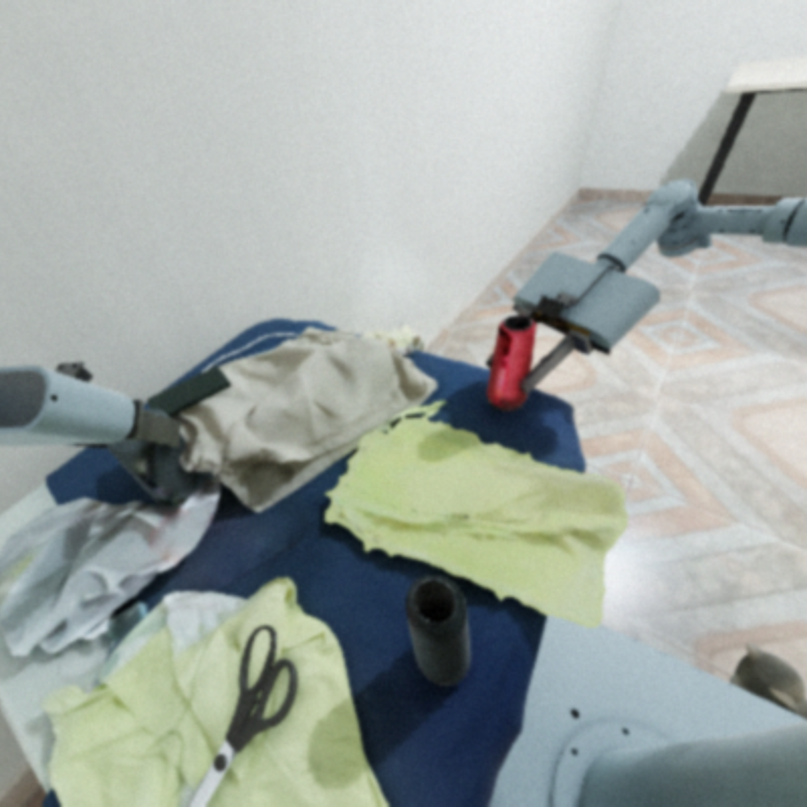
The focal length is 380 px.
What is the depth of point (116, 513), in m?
0.502
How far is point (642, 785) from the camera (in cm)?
39.9
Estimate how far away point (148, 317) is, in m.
0.756
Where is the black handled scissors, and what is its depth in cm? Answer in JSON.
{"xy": [239, 737], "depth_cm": 32.4}
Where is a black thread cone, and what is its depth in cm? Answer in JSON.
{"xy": [444, 608], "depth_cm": 33.9}
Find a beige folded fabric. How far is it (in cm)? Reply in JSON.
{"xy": [327, 402], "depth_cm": 56.9}
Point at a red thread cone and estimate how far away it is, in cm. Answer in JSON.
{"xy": [523, 331], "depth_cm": 46.9}
